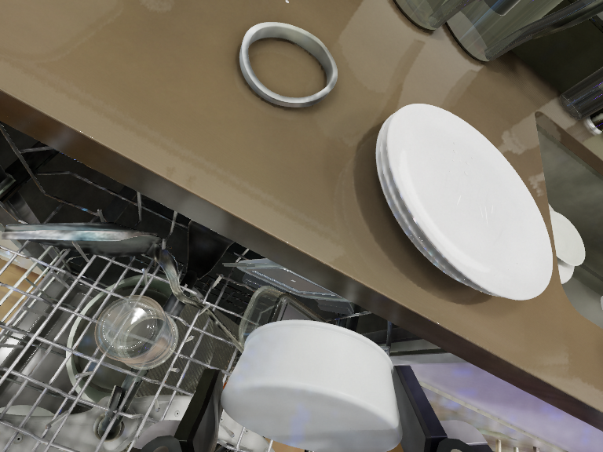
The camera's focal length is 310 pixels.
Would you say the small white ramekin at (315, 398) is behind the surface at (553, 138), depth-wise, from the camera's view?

no

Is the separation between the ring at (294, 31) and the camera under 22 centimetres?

no

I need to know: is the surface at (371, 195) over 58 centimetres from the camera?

no

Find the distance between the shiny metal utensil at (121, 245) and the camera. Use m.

Estimated at 0.435 metres.

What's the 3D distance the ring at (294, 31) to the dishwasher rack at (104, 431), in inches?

Around 19.8 inches, point to point.

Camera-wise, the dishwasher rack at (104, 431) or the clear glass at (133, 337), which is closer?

The clear glass is closer to the camera.

